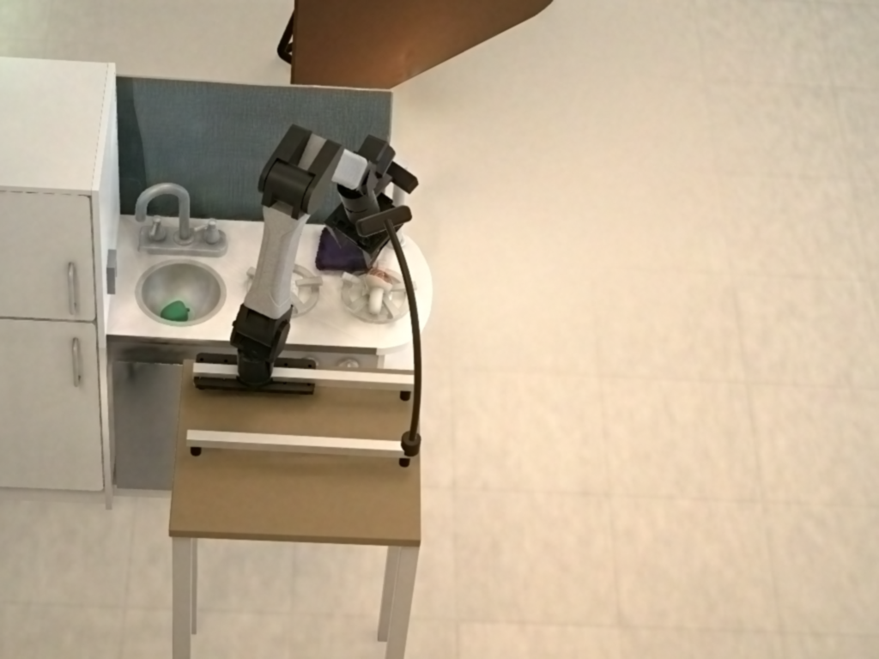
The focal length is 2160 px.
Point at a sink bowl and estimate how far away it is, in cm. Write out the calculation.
Pixel: (197, 296)
Opposite edges: (134, 293), (226, 293)
Size in the image = 226 − 134 = 92 px
Actual size ≈ 16.3 cm
Depth = focal length × actual size ÷ size in the image = 2160 × 16.3 ÷ 92 = 382.7 cm
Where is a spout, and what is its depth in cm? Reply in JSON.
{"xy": [185, 219], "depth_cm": 388.2}
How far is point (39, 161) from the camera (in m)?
3.527
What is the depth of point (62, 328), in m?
3.748
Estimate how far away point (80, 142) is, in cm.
356.5
